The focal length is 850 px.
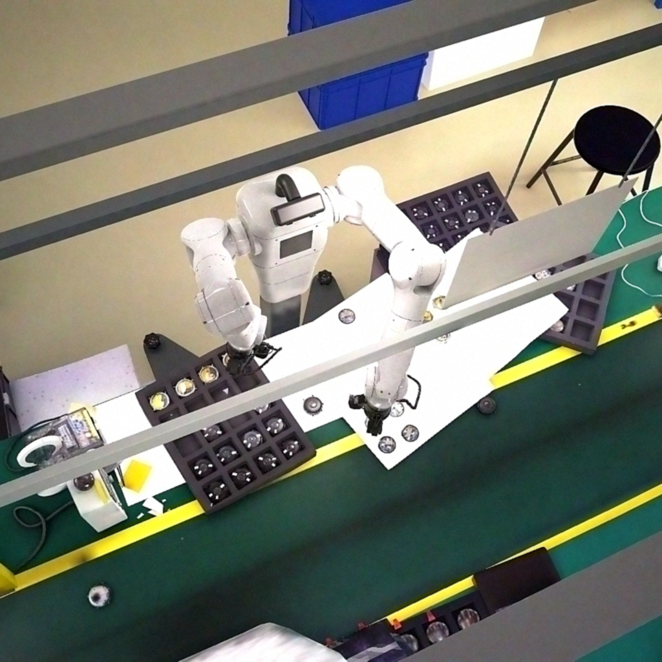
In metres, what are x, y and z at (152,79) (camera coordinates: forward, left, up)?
(1.263, 0.267, 0.375)

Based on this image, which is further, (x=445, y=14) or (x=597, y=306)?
(x=597, y=306)

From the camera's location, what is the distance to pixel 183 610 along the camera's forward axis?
2119 millimetres

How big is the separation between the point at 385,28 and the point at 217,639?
1.50 m

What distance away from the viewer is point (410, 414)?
2.37 meters

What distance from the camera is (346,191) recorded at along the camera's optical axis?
6.931ft

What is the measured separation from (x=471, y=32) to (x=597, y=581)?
882 millimetres

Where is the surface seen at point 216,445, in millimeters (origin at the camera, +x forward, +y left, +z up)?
(2276, 308, -308)

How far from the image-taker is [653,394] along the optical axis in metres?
2.48

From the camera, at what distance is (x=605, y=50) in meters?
1.32

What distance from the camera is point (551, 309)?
252.2cm

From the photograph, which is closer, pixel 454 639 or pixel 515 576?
pixel 454 639

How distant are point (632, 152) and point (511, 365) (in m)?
1.35

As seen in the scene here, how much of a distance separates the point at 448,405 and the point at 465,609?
0.56m

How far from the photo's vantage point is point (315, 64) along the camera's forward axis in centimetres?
129.9

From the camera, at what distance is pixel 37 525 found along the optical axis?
217.8cm

